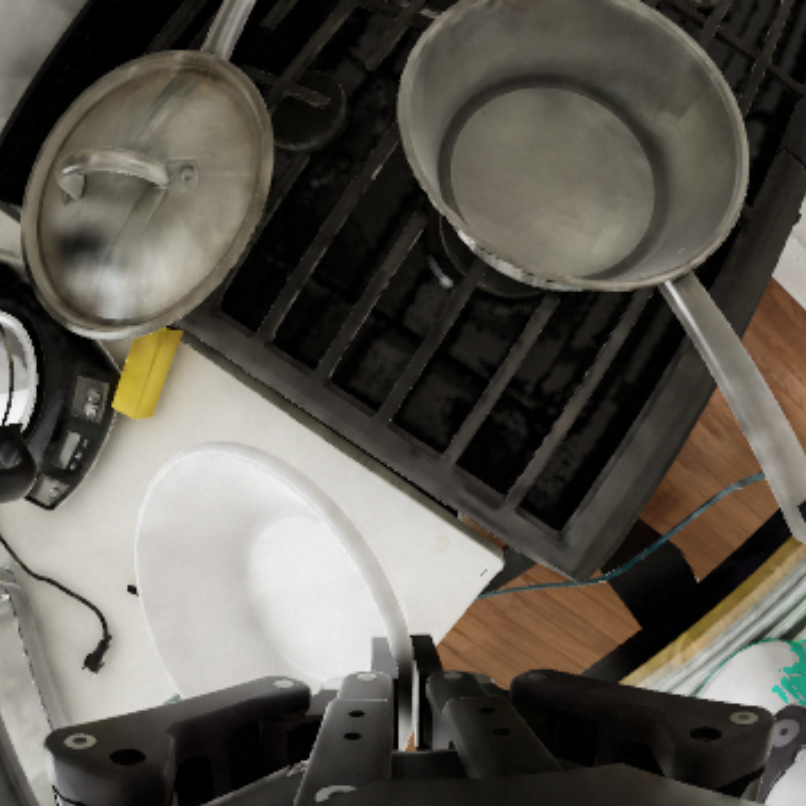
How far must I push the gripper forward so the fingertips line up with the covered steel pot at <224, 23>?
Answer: 7.1 centimetres
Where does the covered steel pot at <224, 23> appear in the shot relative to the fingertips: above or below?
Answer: above
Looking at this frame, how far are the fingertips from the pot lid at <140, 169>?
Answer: 27.1 centimetres
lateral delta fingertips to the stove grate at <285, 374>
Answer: left: 6.9 centimetres
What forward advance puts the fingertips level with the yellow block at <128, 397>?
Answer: 22.7 centimetres
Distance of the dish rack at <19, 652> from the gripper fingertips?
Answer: 44.3 centimetres
